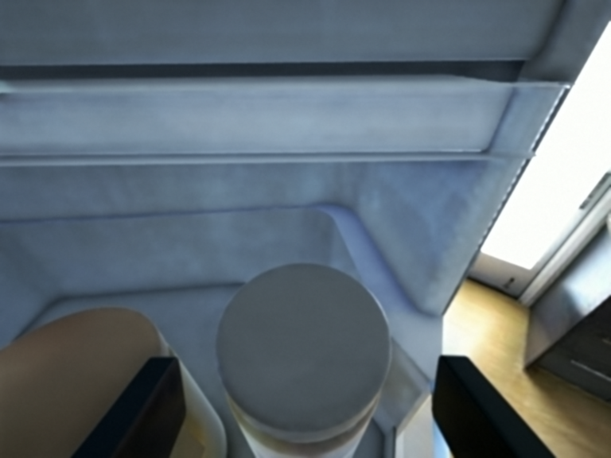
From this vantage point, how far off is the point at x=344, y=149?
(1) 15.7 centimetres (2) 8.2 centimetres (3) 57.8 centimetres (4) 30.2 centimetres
(2) 8.2 centimetres
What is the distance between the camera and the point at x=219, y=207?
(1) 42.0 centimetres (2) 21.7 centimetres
(2) 21.7 centimetres
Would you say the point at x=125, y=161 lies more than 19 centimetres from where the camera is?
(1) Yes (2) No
(2) No
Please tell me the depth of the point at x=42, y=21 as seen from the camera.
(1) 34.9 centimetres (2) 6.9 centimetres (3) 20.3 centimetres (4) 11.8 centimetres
(2) 6.9 centimetres
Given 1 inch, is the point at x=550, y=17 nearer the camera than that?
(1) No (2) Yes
(1) No
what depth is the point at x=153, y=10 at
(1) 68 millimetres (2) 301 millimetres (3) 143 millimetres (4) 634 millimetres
(1) 68 millimetres
